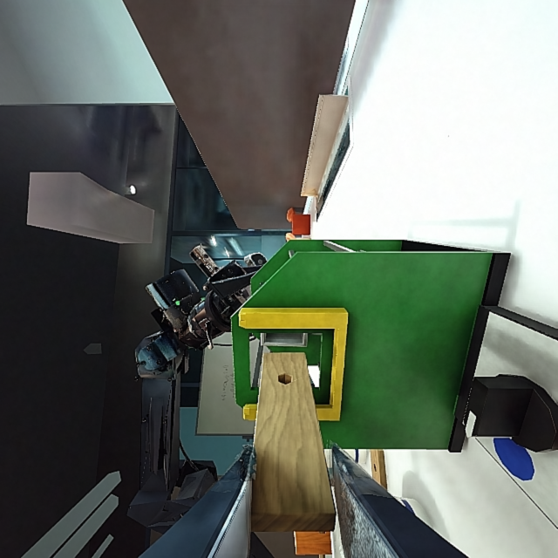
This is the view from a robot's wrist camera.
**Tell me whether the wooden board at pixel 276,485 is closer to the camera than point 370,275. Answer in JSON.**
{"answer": true}

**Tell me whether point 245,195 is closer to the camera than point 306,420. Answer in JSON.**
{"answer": false}

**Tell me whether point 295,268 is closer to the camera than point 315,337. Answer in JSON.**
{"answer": true}

